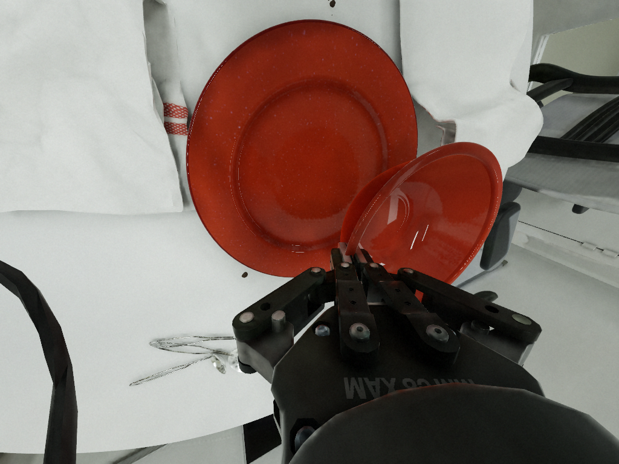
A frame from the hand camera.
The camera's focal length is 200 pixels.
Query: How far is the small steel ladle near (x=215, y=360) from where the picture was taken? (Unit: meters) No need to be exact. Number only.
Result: 0.33
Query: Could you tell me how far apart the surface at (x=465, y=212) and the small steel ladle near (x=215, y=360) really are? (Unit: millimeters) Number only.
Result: 410
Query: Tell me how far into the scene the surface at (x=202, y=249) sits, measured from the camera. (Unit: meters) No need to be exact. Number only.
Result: 0.24
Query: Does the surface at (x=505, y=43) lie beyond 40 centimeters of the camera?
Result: no
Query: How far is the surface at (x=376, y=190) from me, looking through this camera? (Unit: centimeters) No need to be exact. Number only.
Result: 14
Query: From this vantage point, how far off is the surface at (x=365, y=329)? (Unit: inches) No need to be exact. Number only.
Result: 3
